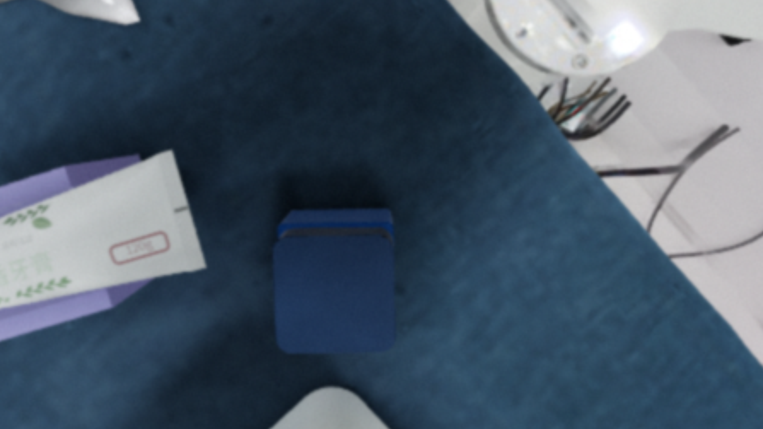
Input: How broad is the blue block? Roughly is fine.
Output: About 6 centimetres across.
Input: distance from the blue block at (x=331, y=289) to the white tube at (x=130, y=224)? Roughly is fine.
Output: It comes to 10 centimetres.
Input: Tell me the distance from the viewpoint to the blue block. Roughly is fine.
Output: Roughly 24 centimetres.
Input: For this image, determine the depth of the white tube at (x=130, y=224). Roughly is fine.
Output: It's about 22 centimetres away.
